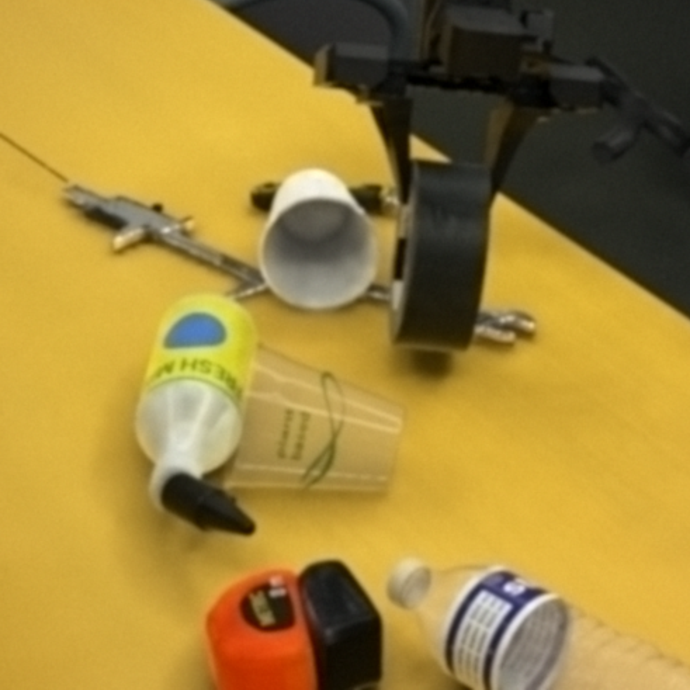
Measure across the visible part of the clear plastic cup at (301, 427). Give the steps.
Real span ≈ 9.9 cm
Opposite edges: (236, 413), (398, 449)
Span in pixels = √((398 - 236)² + (449 - 413)²) = 166 px
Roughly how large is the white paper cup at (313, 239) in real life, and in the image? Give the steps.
Real span ≈ 8.5 cm
Opposite edges: (267, 223), (379, 263)
Span in pixels = √((379 - 267)² + (263 - 223)²) = 119 px
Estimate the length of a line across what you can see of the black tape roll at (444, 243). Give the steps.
Real span ≈ 12.3 cm
Opposite edges: (429, 349), (450, 161)
Span in pixels = √((450 - 429)² + (349 - 161)²) = 189 px
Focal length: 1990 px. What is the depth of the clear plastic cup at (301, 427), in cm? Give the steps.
Distance from the camera = focal length · real span / span in pixels = 1990 · 9.9 / 166 = 118.7 cm
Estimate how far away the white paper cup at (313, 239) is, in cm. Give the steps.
Distance from the camera = focal length · real span / span in pixels = 1990 · 8.5 / 119 = 142.1 cm
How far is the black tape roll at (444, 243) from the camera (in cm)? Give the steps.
Distance from the camera = focal length · real span / span in pixels = 1990 · 12.3 / 189 = 129.5 cm
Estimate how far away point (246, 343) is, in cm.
127.9
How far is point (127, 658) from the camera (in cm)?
106.8
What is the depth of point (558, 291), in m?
1.443
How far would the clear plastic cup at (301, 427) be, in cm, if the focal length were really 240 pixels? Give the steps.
Distance from the camera = focal length · real span / span in pixels = 240 · 9.9 / 166 = 14.3 cm
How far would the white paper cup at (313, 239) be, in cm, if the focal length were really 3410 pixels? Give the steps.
Distance from the camera = focal length · real span / span in pixels = 3410 · 8.5 / 119 = 243.6 cm
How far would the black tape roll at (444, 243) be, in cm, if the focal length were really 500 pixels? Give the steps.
Distance from the camera = focal length · real span / span in pixels = 500 · 12.3 / 189 = 32.5 cm
